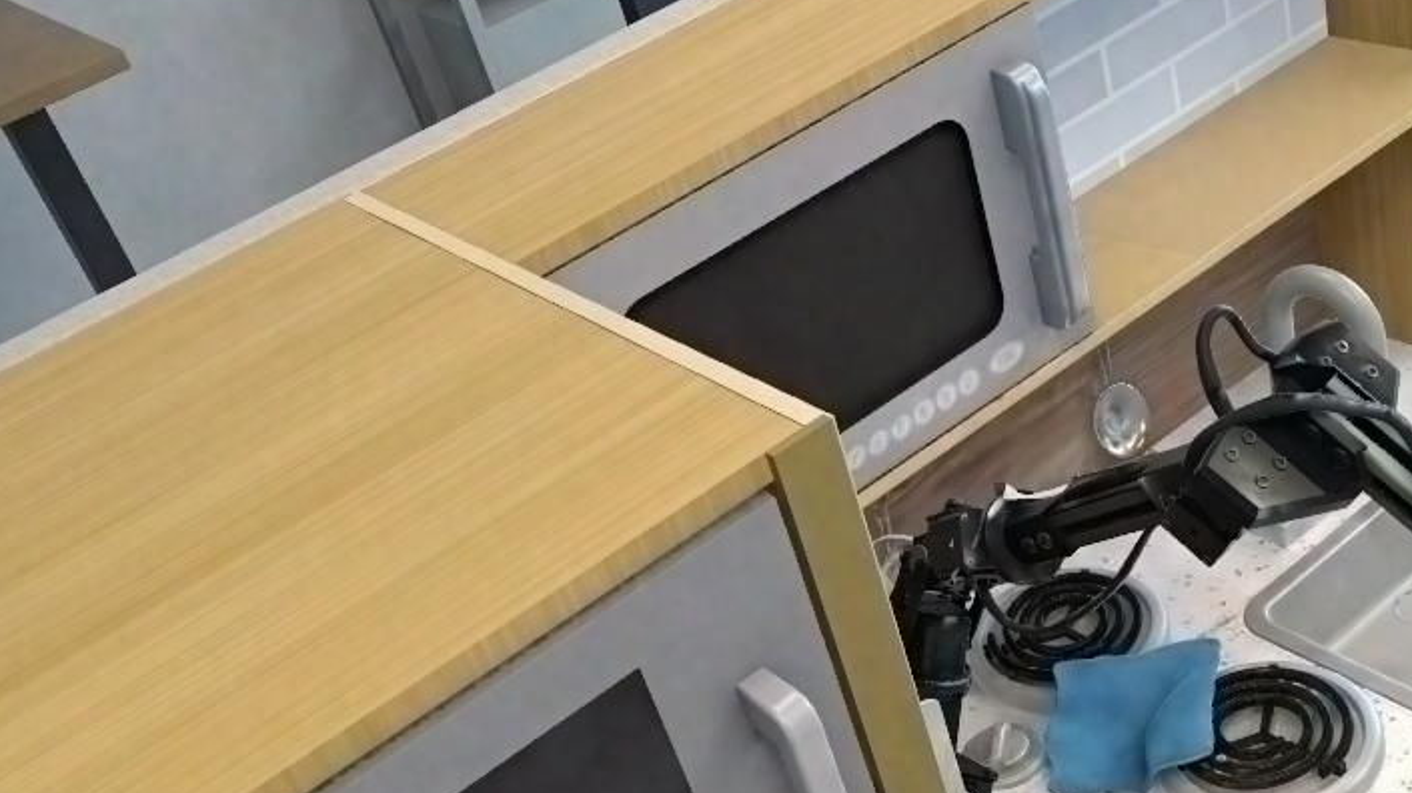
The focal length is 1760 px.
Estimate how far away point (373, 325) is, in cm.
72.9
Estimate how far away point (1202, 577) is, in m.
1.179
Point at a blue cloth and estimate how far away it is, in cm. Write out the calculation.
Location: (1158, 689)
Opposite edges: (1047, 729), (1211, 713)
Size in pixels = sqrt((1211 - 1047)**2 + (729 - 713)**2) = 165 px
Actual size ~ 10.3 cm
Distance from the camera = focal length * actual size / size in pixels = 1760 * 10.3 / 165 = 109.9 cm
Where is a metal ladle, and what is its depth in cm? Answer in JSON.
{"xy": [1122, 421], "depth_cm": 126.1}
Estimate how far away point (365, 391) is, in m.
0.683
